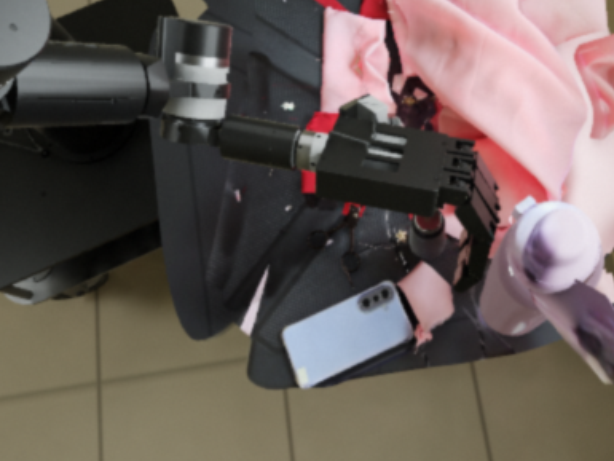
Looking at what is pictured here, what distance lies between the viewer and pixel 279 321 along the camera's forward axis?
3.015 ft

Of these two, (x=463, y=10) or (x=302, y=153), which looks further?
(x=463, y=10)

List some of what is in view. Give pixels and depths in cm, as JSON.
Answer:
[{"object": "pink stitched fabric", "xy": [362, 42], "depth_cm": 98.2}, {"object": "smartphone", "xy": [318, 358], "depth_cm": 88.5}]

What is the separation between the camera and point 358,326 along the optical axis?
0.887 metres

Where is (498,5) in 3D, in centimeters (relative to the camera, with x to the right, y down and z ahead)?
(25.4, -30.0, 82.7)

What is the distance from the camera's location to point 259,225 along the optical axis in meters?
0.962

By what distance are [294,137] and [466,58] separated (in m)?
0.302

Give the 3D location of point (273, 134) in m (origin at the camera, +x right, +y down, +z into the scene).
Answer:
(-0.036, -0.105, 0.708)

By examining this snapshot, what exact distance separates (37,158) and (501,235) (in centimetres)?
97.9

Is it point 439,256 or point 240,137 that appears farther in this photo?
point 439,256

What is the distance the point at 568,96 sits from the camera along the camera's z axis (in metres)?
0.775

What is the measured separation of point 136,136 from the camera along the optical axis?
1354mm

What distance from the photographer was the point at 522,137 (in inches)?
30.74

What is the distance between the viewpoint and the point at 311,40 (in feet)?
3.385

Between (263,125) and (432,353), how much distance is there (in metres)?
0.392

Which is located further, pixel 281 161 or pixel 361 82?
pixel 361 82

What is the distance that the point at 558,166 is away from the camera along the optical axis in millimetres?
766

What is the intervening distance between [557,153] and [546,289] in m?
0.230
